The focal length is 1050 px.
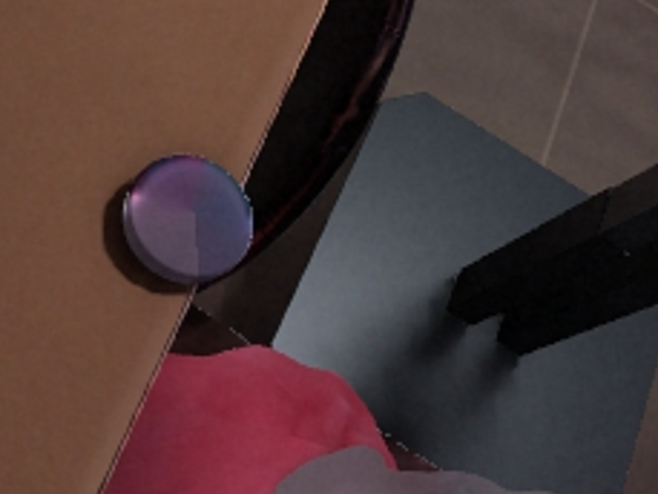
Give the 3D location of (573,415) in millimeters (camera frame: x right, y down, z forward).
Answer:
(374, 263, 1734)

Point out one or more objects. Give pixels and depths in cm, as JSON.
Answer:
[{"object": "small round disc", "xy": [205, 202], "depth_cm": 43.2}]

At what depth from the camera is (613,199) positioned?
4.655 ft

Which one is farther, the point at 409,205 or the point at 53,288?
the point at 409,205

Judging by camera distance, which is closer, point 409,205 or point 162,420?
point 162,420

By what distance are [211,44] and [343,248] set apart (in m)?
1.182

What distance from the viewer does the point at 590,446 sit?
5.671 ft

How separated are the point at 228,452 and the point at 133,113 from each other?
0.527 meters

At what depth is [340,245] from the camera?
65.00 inches

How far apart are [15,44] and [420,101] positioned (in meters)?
1.415

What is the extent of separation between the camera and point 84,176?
16.84 inches

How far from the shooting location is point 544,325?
162.8cm

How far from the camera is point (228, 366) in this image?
3.098ft

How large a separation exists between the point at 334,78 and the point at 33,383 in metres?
0.629

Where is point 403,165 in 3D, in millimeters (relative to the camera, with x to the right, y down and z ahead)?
(117, -133, 1754)

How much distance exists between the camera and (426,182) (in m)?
1.762

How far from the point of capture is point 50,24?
1.456ft

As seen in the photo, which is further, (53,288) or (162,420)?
(162,420)
